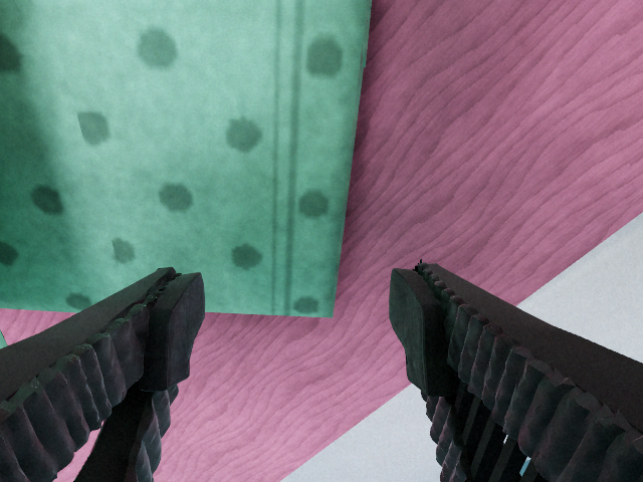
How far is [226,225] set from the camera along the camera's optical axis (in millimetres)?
114

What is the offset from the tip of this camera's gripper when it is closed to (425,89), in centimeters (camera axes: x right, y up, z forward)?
(3.2, 5.0, 1.5)

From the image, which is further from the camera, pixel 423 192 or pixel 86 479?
pixel 423 192

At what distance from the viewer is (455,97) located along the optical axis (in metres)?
0.110

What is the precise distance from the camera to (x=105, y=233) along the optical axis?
11.4 centimetres

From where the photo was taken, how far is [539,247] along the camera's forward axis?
13.7 cm

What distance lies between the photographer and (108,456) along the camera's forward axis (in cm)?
7.1

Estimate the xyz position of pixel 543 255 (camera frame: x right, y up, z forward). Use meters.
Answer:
(0.070, -0.005, 0.139)

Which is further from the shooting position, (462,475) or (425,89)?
(425,89)

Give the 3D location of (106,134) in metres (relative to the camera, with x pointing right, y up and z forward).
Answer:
(-0.052, 0.026, 0.099)

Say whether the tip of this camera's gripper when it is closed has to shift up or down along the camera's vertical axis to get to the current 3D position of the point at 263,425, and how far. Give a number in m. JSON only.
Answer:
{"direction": "down", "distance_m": 0.071}

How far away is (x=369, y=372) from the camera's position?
16.9 cm

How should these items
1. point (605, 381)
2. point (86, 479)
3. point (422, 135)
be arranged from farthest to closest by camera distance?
point (422, 135) > point (86, 479) > point (605, 381)

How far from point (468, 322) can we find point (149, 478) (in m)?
0.061

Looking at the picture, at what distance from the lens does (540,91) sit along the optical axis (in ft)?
0.361

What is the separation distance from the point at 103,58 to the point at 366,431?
327mm

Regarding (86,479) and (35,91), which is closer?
(86,479)

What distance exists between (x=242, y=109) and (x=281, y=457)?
0.562 ft

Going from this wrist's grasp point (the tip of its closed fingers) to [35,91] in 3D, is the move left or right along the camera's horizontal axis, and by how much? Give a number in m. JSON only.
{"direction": "left", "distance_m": 0.059}

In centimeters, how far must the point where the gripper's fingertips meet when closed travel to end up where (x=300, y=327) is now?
6.5

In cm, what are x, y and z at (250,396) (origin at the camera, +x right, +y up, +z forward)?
(-3.0, -6.5, 17.7)

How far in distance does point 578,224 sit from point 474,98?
54 millimetres

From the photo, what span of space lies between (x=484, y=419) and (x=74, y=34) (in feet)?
0.351

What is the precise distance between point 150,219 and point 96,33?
1.80 inches

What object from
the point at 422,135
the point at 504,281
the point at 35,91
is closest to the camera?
the point at 35,91

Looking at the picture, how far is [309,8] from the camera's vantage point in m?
0.087

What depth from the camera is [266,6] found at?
3.40 inches
